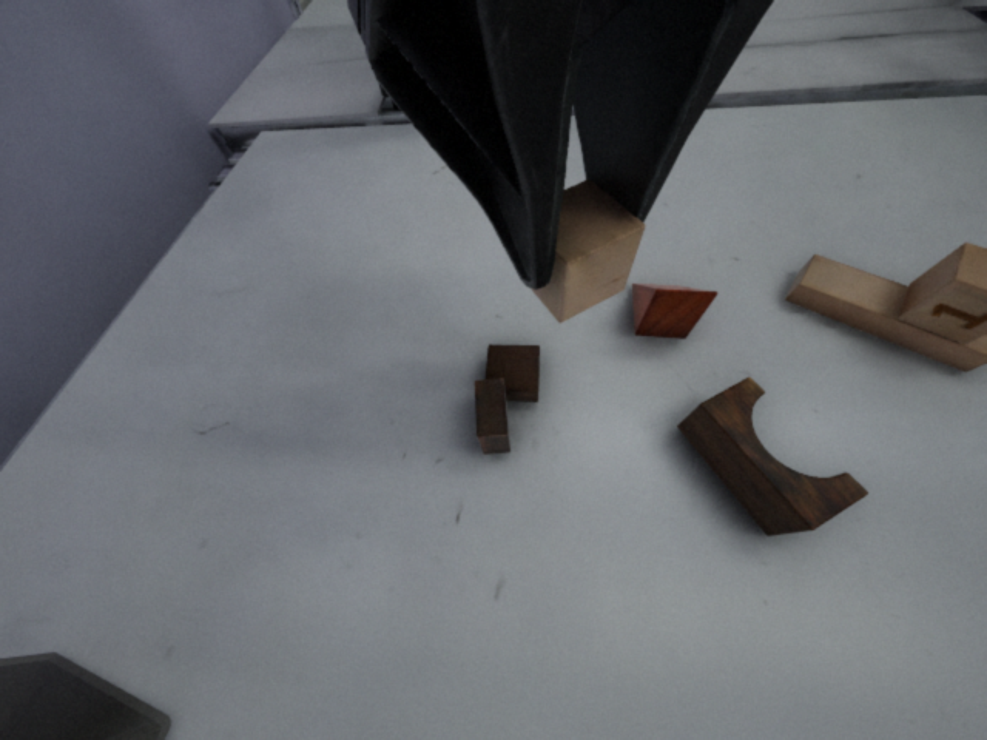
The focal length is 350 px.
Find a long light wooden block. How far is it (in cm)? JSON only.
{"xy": [864, 293], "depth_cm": 20.1}
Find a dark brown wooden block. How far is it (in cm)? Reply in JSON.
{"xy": [768, 500], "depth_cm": 14.8}
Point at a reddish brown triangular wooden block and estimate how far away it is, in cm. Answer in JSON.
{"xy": [688, 306], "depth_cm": 18.8}
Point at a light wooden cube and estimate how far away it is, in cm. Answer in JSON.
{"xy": [602, 259], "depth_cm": 11.2}
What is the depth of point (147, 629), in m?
0.16
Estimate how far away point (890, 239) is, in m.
0.24
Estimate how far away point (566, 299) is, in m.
0.12
